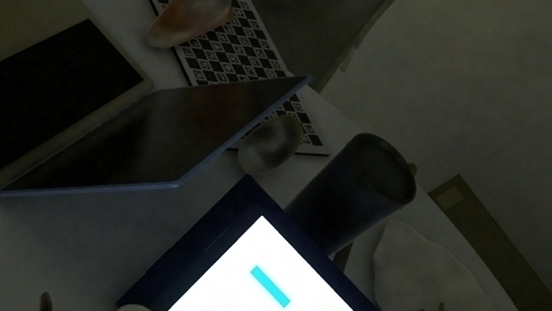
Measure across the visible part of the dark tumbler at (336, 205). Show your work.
Actual size ≈ 8.0 cm
Opposite edges: (313, 177), (361, 235)
Size in the image = √((361 − 313)² + (235 − 177)²) = 75 px
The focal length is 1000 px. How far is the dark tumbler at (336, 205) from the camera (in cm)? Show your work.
Distance = focal length × actual size / size in the image = 1000 × 8.0 / 75 = 106.7 cm
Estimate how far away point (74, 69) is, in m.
1.176
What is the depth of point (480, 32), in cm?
228.8
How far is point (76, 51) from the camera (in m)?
1.197
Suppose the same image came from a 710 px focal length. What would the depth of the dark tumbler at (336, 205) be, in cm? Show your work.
Distance = focal length × actual size / size in the image = 710 × 8.0 / 75 = 75.7 cm
